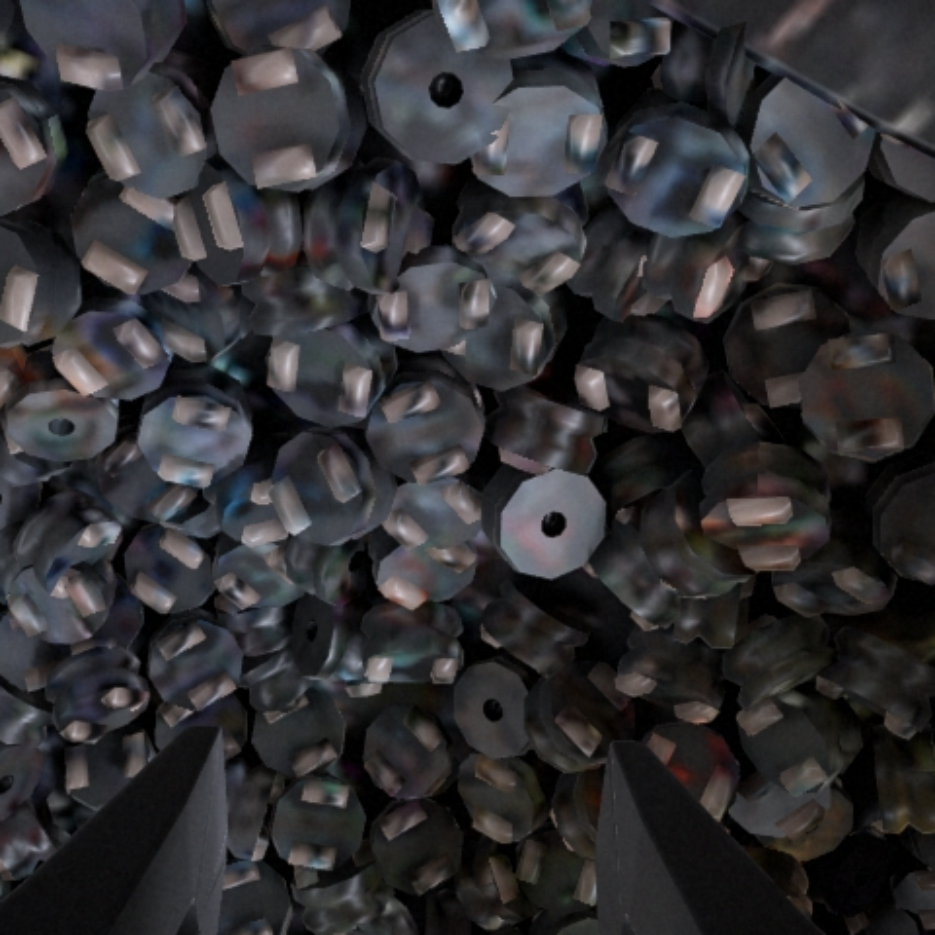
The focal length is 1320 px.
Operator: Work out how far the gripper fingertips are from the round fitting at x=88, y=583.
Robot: ~168 millimeters.
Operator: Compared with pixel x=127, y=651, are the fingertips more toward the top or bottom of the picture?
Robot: Bottom.
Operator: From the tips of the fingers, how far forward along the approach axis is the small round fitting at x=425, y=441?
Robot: ~113 millimeters.
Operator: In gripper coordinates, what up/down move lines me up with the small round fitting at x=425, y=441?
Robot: Down 26 millimeters.
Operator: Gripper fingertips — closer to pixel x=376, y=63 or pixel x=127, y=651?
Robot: Pixel x=376, y=63.
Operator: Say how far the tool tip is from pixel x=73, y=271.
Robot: ~131 millimeters.
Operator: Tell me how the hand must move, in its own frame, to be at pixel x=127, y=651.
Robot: Left 65 millimeters, down 93 millimeters, forward 140 millimeters.
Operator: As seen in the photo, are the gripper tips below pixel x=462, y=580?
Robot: Yes.
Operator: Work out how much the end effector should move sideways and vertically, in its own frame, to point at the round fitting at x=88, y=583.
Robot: Left 70 millimeters, down 72 millimeters.
